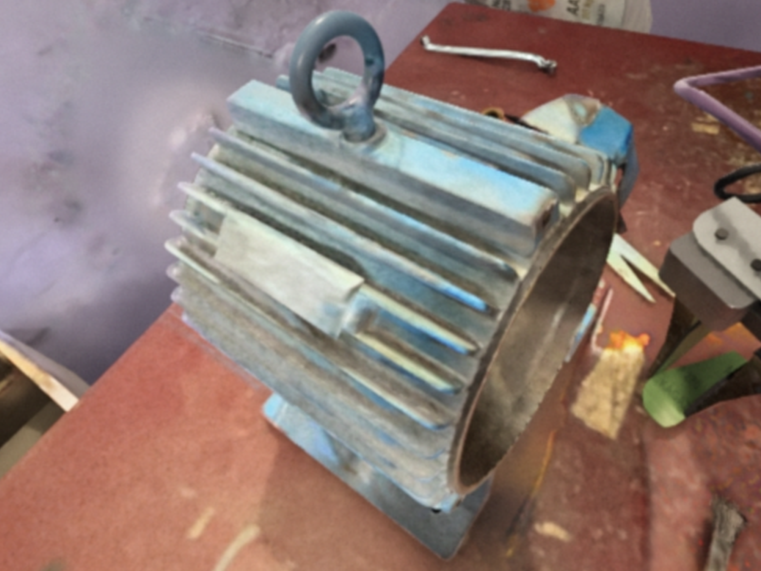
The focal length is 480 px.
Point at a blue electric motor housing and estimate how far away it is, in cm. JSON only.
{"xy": [353, 306], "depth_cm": 18.9}
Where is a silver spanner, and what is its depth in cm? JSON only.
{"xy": [549, 68], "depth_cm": 61.2}
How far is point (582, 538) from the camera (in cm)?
31.3
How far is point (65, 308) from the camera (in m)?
0.77
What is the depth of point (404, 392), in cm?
18.9
